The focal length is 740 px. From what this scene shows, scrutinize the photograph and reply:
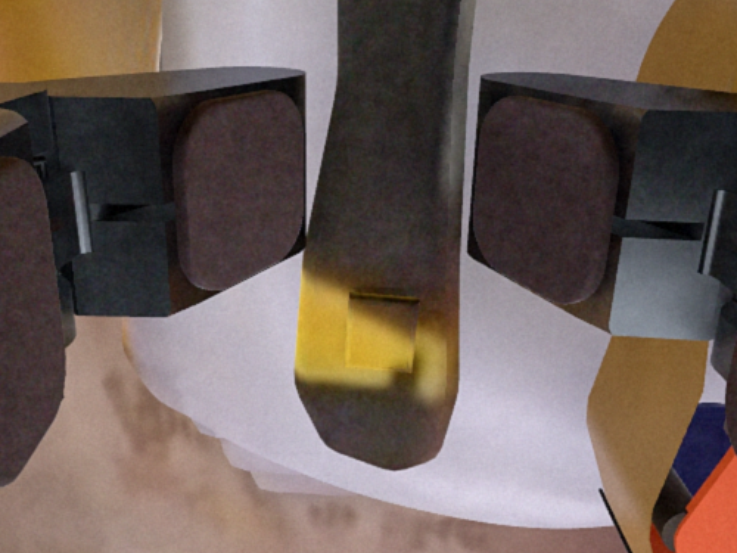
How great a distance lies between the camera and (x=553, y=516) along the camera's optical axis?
0.228 metres

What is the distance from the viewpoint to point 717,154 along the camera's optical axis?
100 millimetres

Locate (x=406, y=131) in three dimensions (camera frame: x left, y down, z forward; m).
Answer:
(-0.007, -0.027, 0.137)

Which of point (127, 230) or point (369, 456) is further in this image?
point (369, 456)

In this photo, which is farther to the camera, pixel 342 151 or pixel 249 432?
pixel 249 432

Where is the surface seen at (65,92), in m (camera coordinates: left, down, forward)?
(0.043, -0.026, 0.104)

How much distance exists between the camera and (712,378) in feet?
0.690

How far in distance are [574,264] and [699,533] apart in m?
0.064

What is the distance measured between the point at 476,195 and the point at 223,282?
0.155 feet

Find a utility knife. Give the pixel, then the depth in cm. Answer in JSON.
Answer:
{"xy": [420, 21], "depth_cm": 13.0}

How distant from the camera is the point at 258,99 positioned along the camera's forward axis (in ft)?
0.381

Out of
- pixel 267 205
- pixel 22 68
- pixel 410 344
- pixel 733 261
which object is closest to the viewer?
pixel 733 261

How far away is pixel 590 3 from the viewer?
0.177 meters

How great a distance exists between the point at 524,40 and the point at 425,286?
69mm

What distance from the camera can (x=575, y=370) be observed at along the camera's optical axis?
0.206 m

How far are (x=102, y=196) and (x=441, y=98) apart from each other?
0.063m

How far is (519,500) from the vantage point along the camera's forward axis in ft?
0.740

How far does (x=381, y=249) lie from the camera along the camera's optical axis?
0.145 meters
